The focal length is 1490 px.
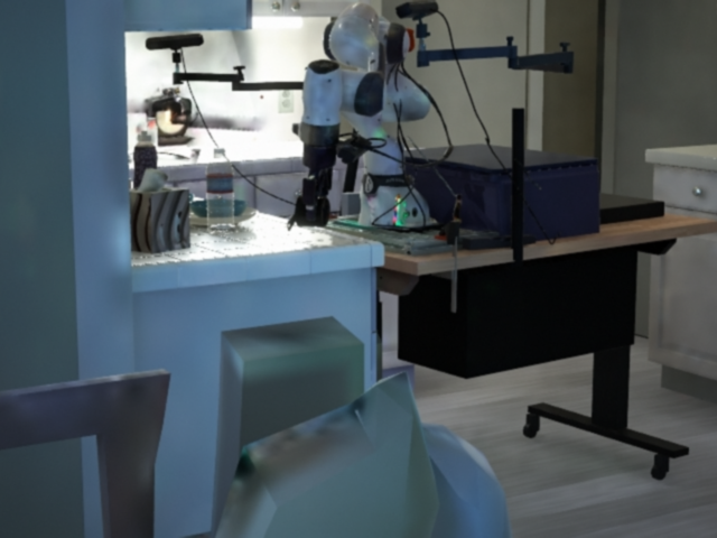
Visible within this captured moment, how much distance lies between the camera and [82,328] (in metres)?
2.924

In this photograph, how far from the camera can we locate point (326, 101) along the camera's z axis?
3265mm

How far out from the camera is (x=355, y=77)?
3338 mm

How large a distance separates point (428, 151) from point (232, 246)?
4.203ft

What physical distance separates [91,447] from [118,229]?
1.452 feet

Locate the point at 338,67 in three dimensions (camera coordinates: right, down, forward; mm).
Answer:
(-43, -443, 3275)

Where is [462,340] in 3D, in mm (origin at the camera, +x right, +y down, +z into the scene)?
(288, 198, 4142)

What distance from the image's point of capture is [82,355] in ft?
9.620

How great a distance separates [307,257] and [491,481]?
1680 millimetres

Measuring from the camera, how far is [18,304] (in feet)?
9.346

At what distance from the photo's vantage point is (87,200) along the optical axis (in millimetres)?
2890

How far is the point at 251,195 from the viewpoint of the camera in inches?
201.85

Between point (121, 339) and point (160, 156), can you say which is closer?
point (121, 339)

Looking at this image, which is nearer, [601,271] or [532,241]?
[532,241]

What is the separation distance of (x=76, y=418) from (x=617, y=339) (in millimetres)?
2725

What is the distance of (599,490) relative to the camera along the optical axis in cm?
448.1

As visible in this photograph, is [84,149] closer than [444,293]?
Yes
